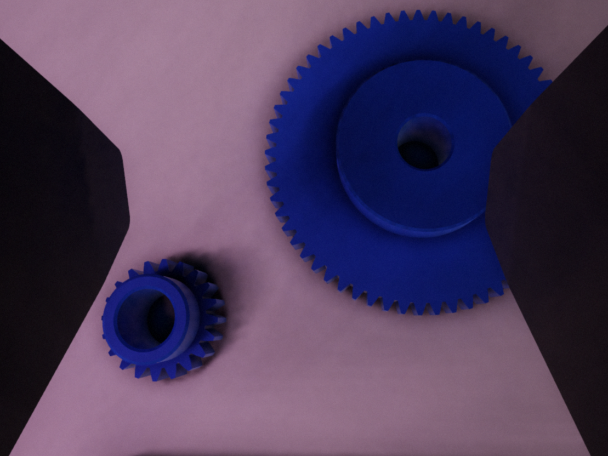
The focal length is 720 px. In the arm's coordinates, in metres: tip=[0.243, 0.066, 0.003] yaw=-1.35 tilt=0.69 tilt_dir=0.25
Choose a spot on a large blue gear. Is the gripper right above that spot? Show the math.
Large blue gear: pixel (356, 110)
Where the gripper would land: (318, 225)
Gap right in the image ≈ 0.008 m
Gap up in the image ≈ 0.020 m
Image right, in the arm's axes = (cos(yaw), sin(yaw)) = (cos(-1.35), sin(-1.35)) = (0.219, -0.976)
Image up, in the arm's axes = (-sin(yaw), cos(yaw)) = (0.976, 0.219)
Move = gap right × image right + gap up × image up = 0.008 × (0.219, -0.976) + 0.020 × (0.976, 0.219) = (0.021, -0.003) m
Goal = tip + move = (0.243, 0.066) + (0.021, -0.003) = (0.264, 0.063) m
Distance to move = √(0.021² + (-0.003)²) = 0.021 m
Lined up (within 0.02 m)? 0.021 ≥ 0.02, so no
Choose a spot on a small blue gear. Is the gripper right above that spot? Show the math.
Small blue gear: pixel (155, 355)
Where the gripper would land: (318, 225)
Gap right in the image ≈ -0.028 m
Gap up in the image ≈ -0.023 m
Image right, in the arm's axes = (cos(yaw), sin(yaw)) = (cos(-1.35), sin(-1.35)) = (0.219, -0.976)
Image up, in the arm's axes = (-sin(yaw), cos(yaw)) = (0.976, 0.219)
Move = gap right × image right + gap up × image up = -0.028 × (0.219, -0.976) + (-0.023) × (0.976, 0.219) = (-0.029, 0.022) m
Goal = tip + move = (0.243, 0.066) + (-0.029, 0.022) = (0.214, 0.088) m
Distance to move = √((-0.029)² + 0.022²) = 0.036 m
Lined up (within 0.02 m)? 0.036 ≥ 0.02, so no
